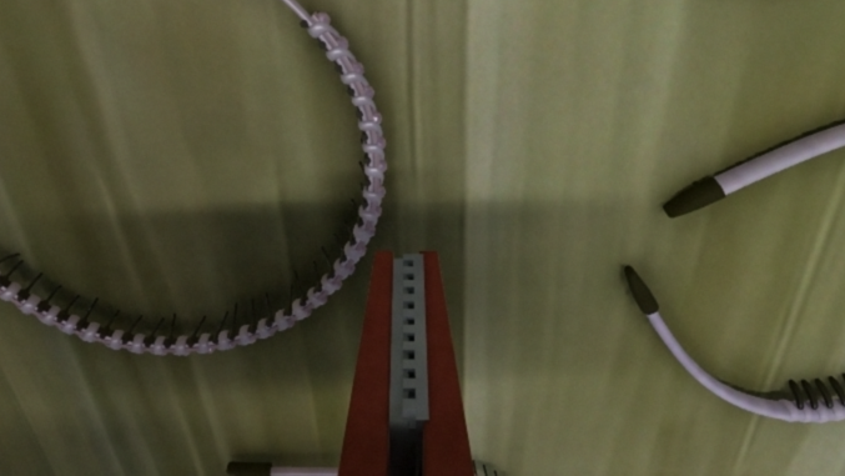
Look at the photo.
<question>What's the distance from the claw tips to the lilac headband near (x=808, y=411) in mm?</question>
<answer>Estimated at 200 mm.</answer>
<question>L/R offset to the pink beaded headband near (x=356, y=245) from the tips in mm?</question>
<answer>Roughly 15 mm to the left for the pink beaded headband near (x=356, y=245).</answer>
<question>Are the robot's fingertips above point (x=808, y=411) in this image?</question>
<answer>Yes.</answer>
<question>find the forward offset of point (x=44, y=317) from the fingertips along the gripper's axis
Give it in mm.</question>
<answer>Approx. 42 mm.</answer>
